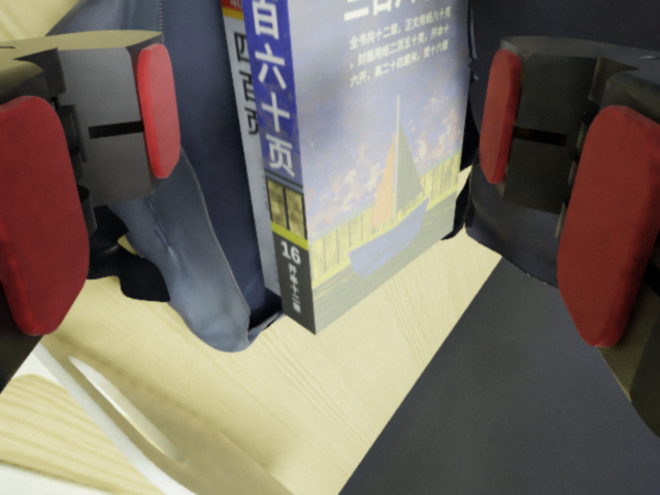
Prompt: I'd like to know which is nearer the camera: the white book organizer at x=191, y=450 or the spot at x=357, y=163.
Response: the white book organizer at x=191, y=450

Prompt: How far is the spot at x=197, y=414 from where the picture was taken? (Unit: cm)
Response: around 37.9cm

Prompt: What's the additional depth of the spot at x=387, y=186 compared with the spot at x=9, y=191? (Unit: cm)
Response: around 25.7cm

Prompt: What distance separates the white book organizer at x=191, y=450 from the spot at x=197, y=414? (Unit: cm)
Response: around 13.8cm

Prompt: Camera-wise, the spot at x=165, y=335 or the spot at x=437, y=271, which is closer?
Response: the spot at x=165, y=335

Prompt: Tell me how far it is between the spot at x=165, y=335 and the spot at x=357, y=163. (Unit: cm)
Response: around 16.3cm

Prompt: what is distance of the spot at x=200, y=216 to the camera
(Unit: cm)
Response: around 28.7cm

